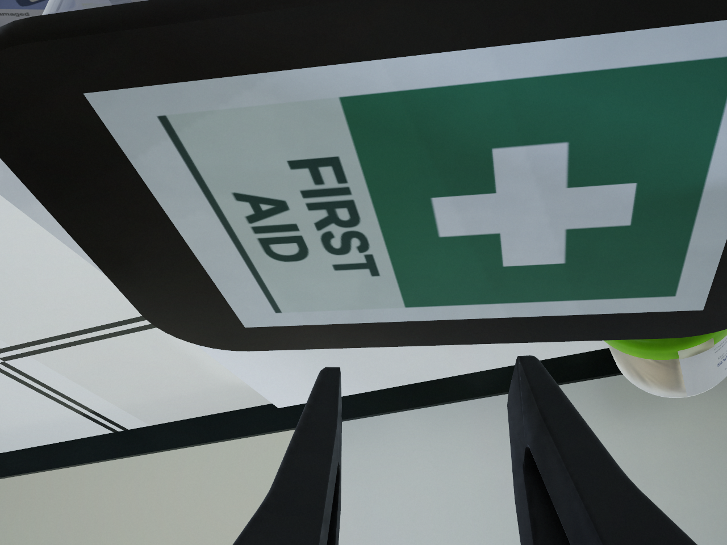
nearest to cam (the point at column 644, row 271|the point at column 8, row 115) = the point at column 8, row 115
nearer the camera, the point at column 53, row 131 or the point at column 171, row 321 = the point at column 53, row 131
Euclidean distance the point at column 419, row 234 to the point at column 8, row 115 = 9.7 centimetres
